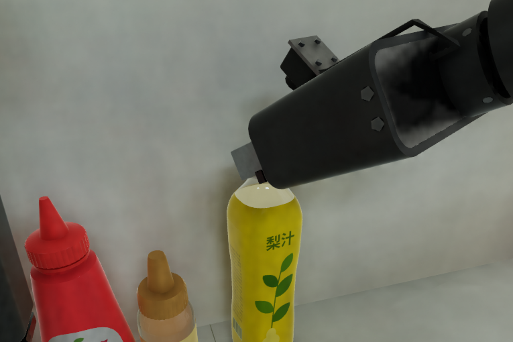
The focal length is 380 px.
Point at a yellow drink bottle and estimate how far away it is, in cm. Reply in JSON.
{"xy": [274, 234], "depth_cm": 29.9}
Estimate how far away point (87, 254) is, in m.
0.27
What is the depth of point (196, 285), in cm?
40.0
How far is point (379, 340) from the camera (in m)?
0.40
